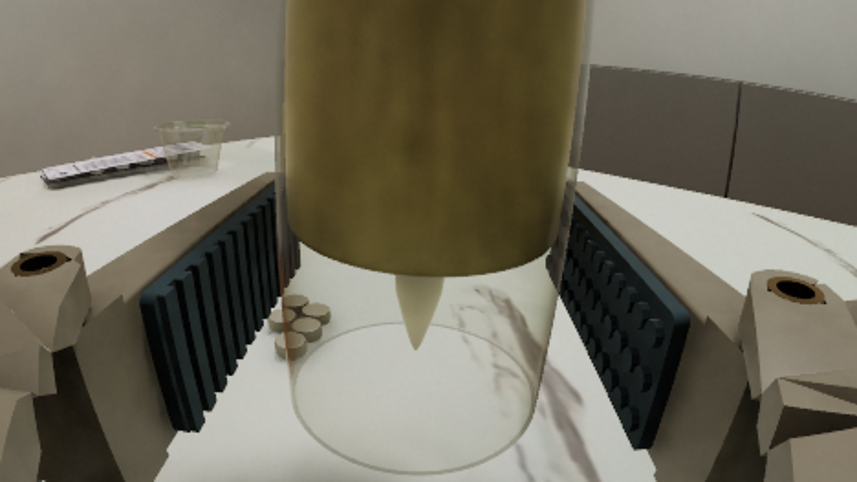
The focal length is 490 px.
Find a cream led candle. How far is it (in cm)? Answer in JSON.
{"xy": [491, 66], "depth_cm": 5.7}
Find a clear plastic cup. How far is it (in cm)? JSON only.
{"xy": [185, 154], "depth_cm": 38.4}
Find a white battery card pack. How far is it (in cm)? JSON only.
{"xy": [147, 158], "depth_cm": 40.8}
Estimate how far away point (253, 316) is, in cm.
7.3
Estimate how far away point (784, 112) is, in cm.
78.7
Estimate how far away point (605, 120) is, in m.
1.06
